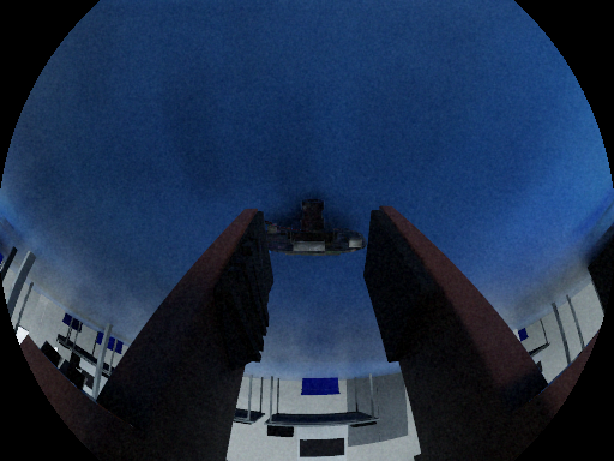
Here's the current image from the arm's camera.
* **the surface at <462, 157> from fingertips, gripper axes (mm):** 94 right, then 30 up, then 58 forward
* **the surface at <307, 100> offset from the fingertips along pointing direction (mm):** 48
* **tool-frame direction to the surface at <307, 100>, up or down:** up
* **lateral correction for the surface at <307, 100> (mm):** 5 left
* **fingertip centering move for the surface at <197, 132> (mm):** 65 left, then 40 up
